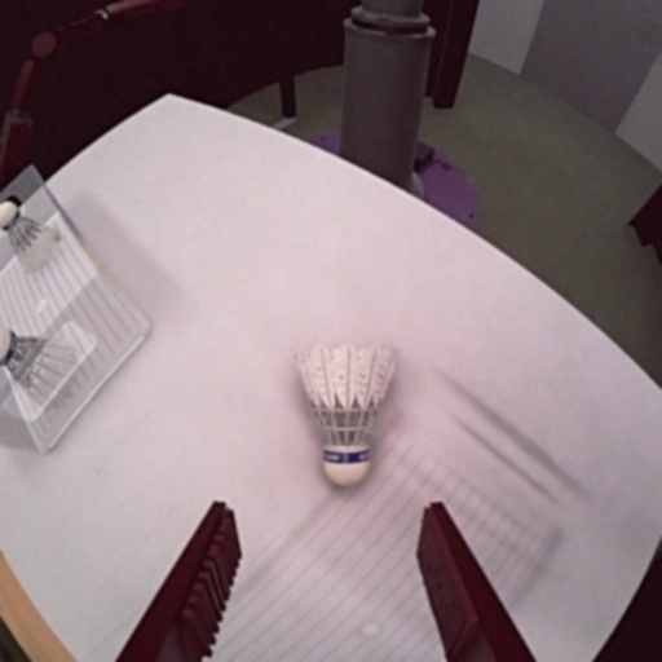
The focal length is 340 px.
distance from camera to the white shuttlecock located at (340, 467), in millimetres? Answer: 169mm
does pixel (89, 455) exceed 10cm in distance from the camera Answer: yes
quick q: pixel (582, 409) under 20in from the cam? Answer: yes
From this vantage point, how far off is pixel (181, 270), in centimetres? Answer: 25.1cm
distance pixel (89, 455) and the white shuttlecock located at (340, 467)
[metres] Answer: 0.182m
